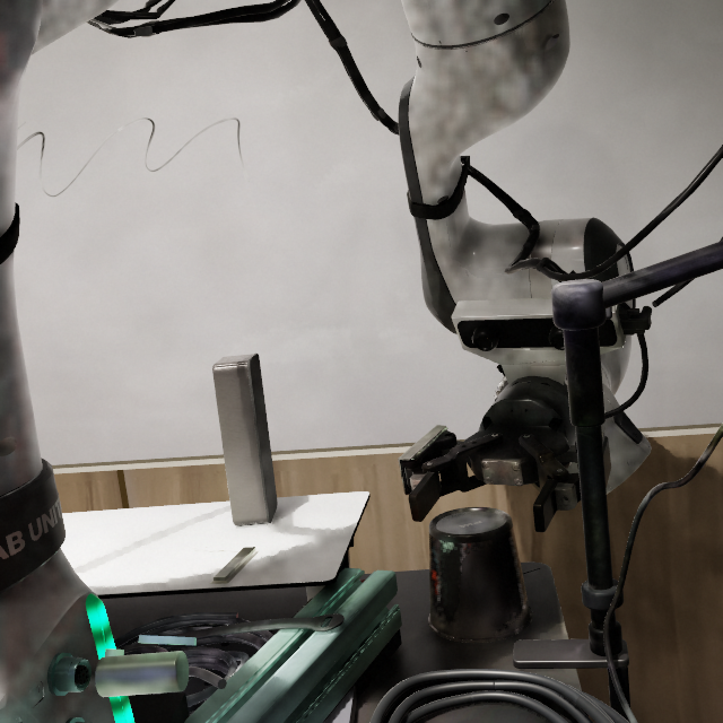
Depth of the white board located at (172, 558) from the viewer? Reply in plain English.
The white board located at (172, 558) sits about 0.70 meters away.
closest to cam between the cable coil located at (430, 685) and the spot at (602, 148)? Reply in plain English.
The cable coil located at (430, 685), by the look of it.
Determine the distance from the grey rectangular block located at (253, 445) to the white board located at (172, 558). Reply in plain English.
Roughly 0.10 meters.
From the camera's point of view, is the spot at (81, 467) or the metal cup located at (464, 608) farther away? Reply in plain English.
I'd go with the spot at (81, 467).
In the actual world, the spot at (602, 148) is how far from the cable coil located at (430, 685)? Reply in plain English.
Roughly 0.63 meters.
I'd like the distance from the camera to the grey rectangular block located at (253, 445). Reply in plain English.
The depth is 0.75 meters.
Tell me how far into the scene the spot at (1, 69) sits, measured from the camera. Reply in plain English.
That's 0.33 meters.
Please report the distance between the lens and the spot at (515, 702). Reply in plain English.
Roughly 0.57 meters from the viewpoint.
